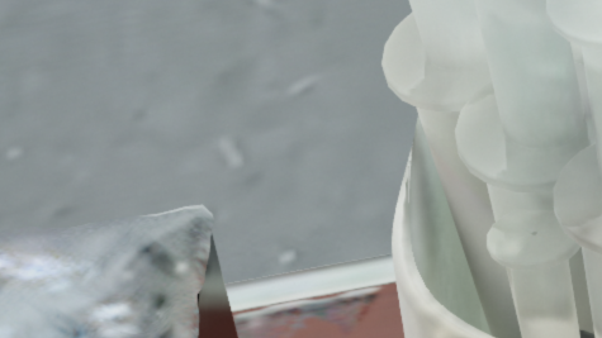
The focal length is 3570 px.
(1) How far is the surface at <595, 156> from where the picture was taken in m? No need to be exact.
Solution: approximately 0.49 m
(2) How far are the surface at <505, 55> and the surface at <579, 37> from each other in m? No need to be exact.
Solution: approximately 0.03 m
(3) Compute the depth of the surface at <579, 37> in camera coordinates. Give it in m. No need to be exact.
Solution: approximately 0.46 m
